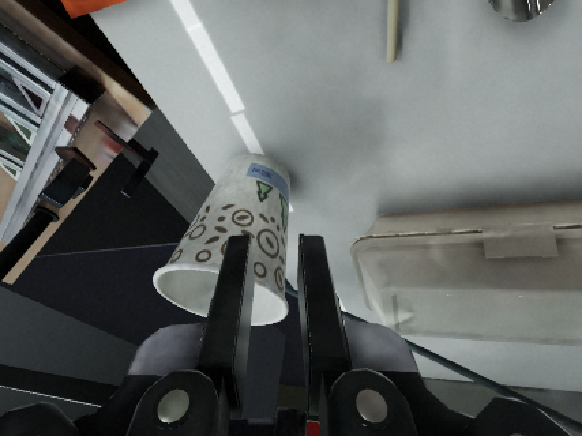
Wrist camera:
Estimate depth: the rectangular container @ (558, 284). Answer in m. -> 0.187
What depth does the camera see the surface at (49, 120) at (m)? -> 0.351
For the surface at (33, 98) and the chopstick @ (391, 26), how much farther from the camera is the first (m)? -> 0.194
